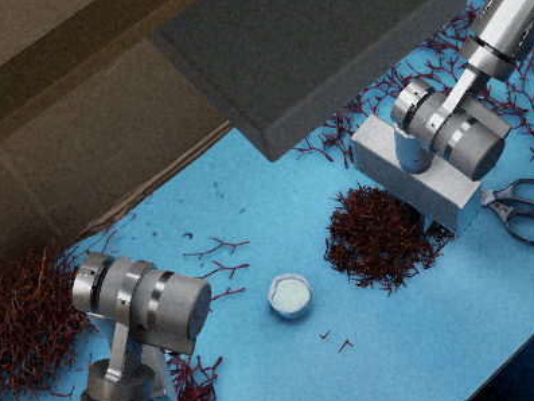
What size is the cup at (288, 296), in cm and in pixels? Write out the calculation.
Real size ~ 5.6 cm
Opposite edges: (280, 313), (299, 274)
Apparent size = sqrt((299 - 280)**2 + (313 - 274)**2) = 43 px
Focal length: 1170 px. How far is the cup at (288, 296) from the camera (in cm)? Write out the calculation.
Depth = focal length * real size / apparent size = 1170 * 5.6 / 43 = 152.4 cm
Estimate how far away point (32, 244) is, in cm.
152.4
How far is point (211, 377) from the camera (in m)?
1.475
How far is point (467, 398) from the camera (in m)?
1.467
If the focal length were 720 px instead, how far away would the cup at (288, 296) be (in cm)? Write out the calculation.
Depth = focal length * real size / apparent size = 720 * 5.6 / 43 = 93.8 cm
